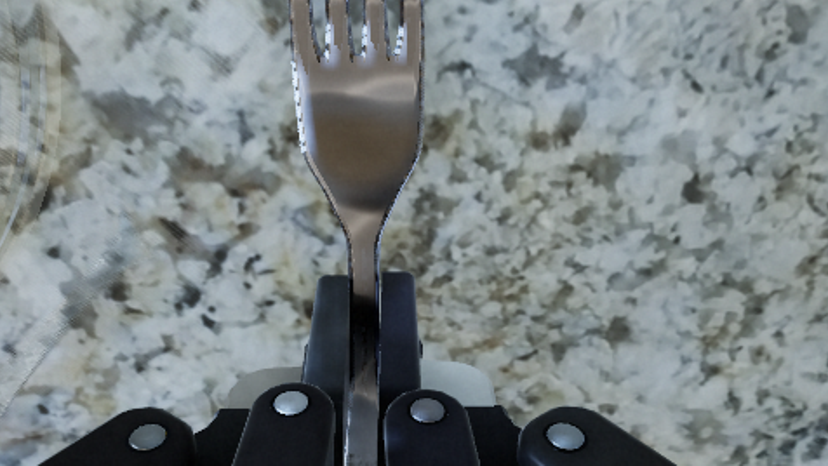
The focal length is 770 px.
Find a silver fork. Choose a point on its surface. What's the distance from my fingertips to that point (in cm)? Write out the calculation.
Where the fingertips would meet: pixel (365, 316), depth: about 15.3 cm
Silver fork: pixel (357, 138), depth: about 13.7 cm
Ahead = object depth - fingertip depth = 13.7 - 15.3 = -1.6 cm
Right of the fingertips: about -0.1 cm
Down from the fingertips: about -3.5 cm
Straight-line distance = sqrt(ahead^2 + right^2 + down^2) = sqrt((-1.6)^2 + (-0.1)^2 + (-3.5)^2) = 3.8 cm
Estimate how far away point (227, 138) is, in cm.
19.7
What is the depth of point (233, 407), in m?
0.12
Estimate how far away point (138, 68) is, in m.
0.19
